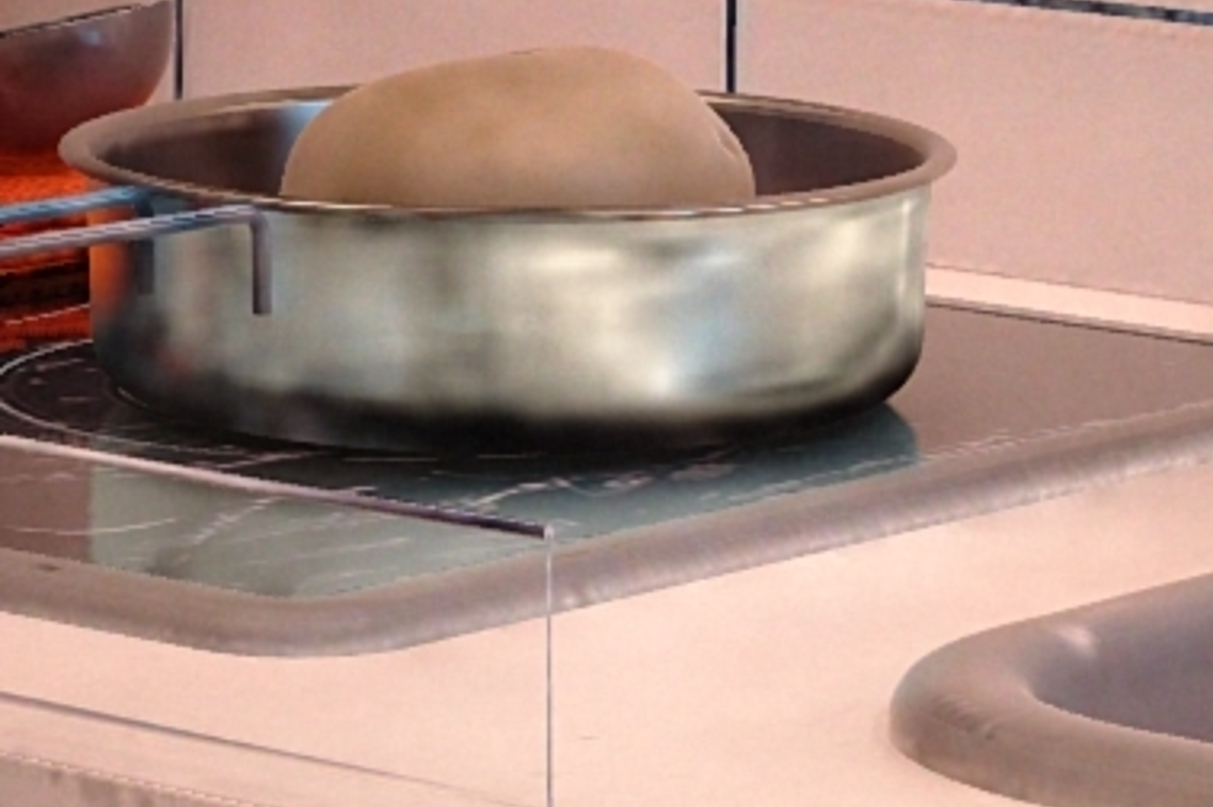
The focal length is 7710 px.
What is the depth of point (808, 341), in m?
0.831
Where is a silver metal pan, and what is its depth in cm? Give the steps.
Location: (286, 280)
Opposite edges: (90, 263), (924, 278)
Size in pixels = √((924 − 90)² + (278 − 263)²) = 834 px
Physical size ≈ 9.1 cm
Distance from the camera = focal length × physical size / size in pixels = 7710 × 9.1 / 834 = 84.1 cm
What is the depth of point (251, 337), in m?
0.824
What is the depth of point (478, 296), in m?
0.815
